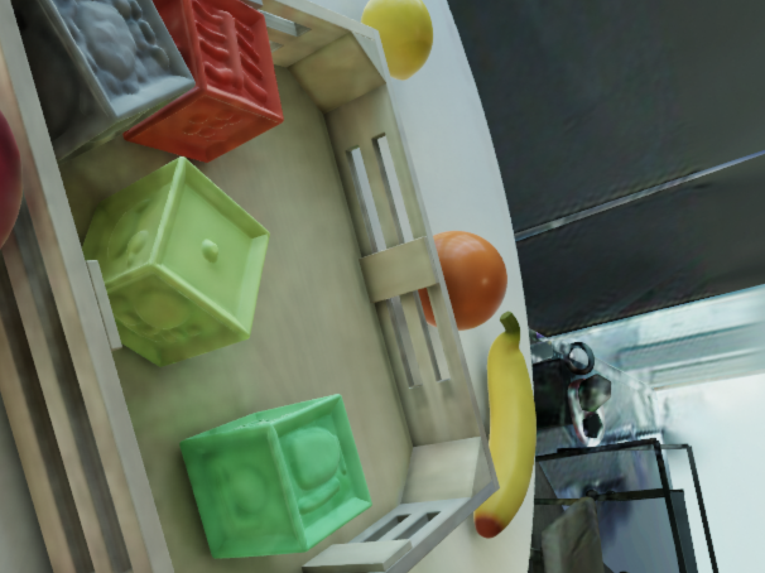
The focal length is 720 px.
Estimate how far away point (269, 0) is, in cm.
35.9
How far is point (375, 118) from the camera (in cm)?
45.5
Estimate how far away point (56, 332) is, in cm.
24.4
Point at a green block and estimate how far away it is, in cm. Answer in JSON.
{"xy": [282, 457], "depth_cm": 28.5}
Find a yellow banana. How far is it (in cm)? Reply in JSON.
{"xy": [513, 467], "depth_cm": 55.1}
